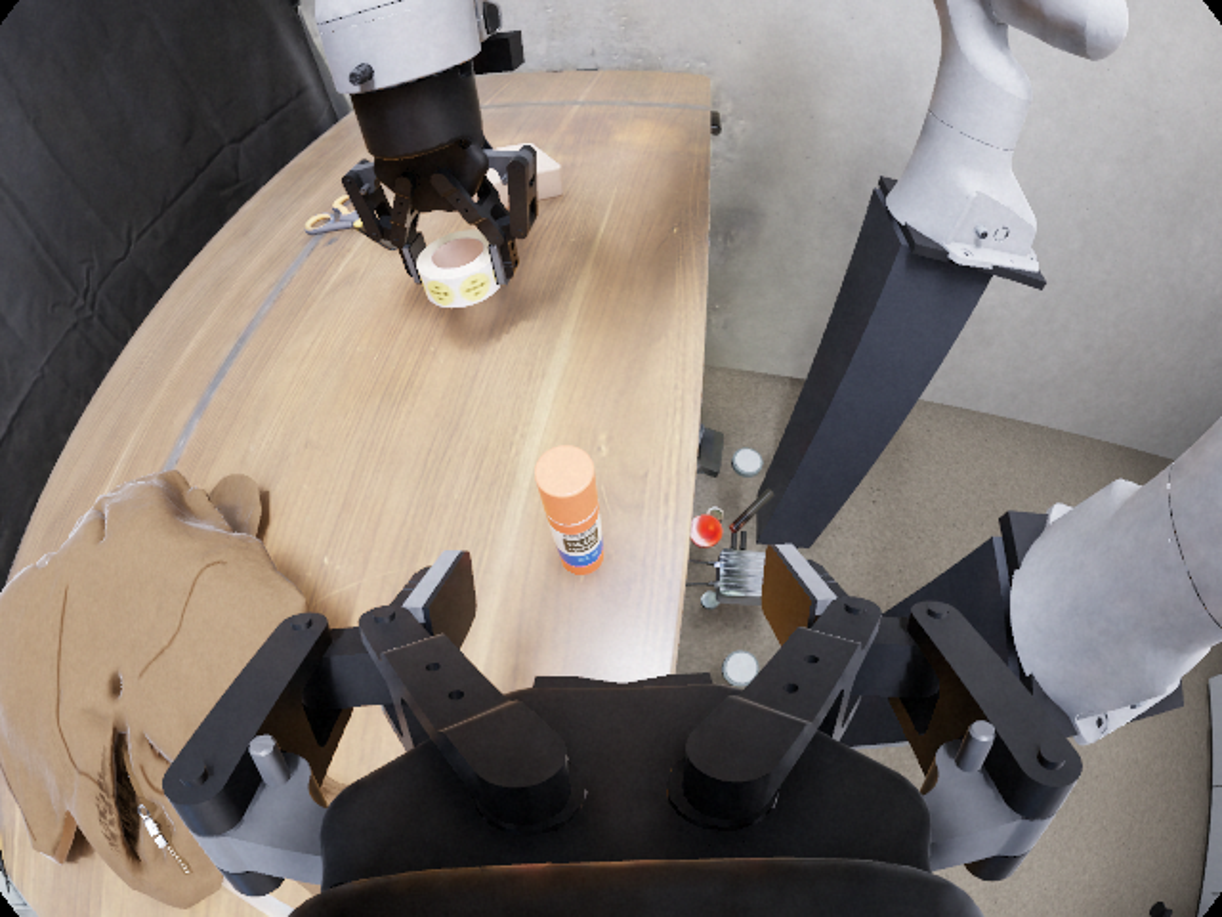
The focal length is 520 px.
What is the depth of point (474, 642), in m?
0.285
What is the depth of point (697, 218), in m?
0.506
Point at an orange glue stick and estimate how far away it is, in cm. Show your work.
Location: (585, 539)
Edge pixels: (555, 546), (601, 536)
Span in the image = sqrt((601 - 555)**2 + (546 - 536)**2) = 47 px
Real span ~ 2.5 cm
Distance from the camera = focal length * real span / span in the image = 520 * 2.5 / 47 = 27.7 cm
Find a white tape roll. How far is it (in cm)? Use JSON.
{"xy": [453, 272], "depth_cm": 33.5}
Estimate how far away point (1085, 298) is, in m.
0.950
